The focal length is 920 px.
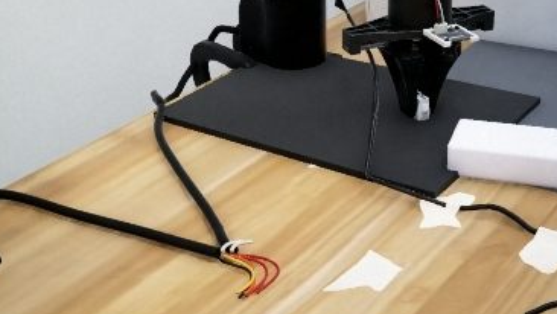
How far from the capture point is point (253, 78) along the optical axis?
98.3cm

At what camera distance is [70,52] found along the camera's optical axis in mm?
1202

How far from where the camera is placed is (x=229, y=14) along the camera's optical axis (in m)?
1.46

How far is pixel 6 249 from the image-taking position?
71.1 centimetres

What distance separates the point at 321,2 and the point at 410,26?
18.7 cm

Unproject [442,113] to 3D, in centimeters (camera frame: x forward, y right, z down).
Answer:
(88.2, 15.5, -4.1)

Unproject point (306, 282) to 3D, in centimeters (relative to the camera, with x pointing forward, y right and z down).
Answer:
(65.6, 2.0, 8.9)

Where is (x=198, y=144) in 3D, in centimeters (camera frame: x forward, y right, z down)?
(86.2, -7.5, -1.2)

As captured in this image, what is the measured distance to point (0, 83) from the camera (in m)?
1.12

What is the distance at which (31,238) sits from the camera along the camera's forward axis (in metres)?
0.72

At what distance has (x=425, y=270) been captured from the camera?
664mm

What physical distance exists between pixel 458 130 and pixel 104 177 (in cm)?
31.2

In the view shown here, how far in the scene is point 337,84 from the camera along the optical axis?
957mm

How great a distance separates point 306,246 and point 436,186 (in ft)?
0.42

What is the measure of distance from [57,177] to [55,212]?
0.230 ft

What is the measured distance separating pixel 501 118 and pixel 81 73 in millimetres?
600

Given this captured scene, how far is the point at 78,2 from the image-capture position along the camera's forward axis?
1.19m

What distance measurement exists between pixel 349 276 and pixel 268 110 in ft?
0.94
